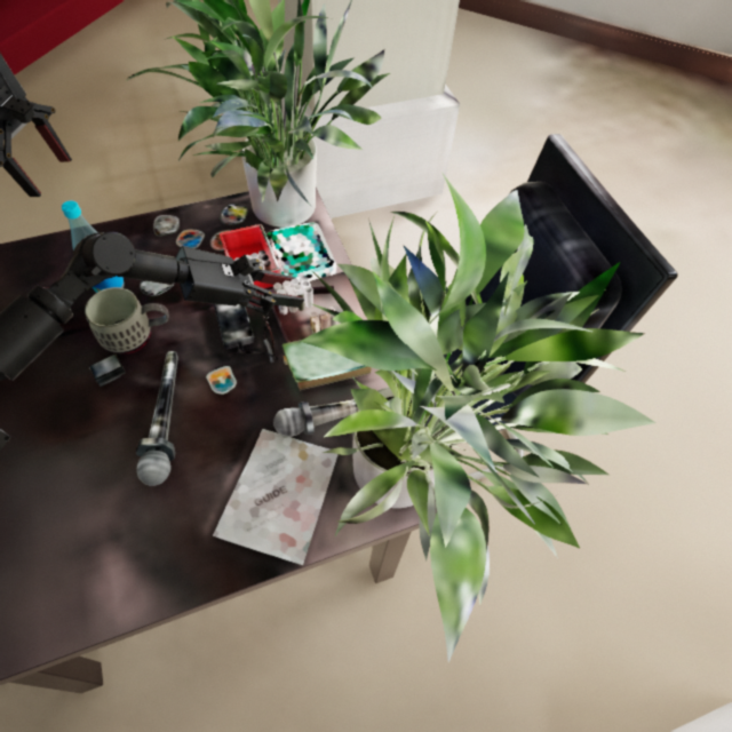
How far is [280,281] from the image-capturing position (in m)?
1.11

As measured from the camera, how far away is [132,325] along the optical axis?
107.4cm

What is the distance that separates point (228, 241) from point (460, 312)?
74.0 cm

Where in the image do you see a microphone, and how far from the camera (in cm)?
[158, 472], 94.8 cm

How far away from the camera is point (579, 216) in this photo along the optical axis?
1.22 metres

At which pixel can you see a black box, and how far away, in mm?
(230, 332), 1143 mm

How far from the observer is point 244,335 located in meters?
1.14

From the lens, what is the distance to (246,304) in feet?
3.35

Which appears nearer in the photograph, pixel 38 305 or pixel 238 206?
pixel 38 305

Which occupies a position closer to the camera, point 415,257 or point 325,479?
point 415,257

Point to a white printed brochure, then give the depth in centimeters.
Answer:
[278,487], 99.4 centimeters

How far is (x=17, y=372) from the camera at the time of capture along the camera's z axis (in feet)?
2.52

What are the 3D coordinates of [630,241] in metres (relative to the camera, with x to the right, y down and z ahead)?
(0.510, -0.239, 1.102)

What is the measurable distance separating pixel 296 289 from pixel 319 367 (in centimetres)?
15.7

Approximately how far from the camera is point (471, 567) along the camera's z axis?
0.62 m

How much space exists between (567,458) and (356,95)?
0.92 meters

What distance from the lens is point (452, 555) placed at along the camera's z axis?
2.004ft

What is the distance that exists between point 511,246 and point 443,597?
1.401ft

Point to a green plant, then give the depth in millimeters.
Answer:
[273, 158], 1231 millimeters

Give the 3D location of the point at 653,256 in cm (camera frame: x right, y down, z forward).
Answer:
(53.7, -20.4, 106.8)

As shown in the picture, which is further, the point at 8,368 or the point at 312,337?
the point at 8,368

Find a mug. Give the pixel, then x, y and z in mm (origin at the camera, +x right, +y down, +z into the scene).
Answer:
(118,335), at (-463, -57, 1071)
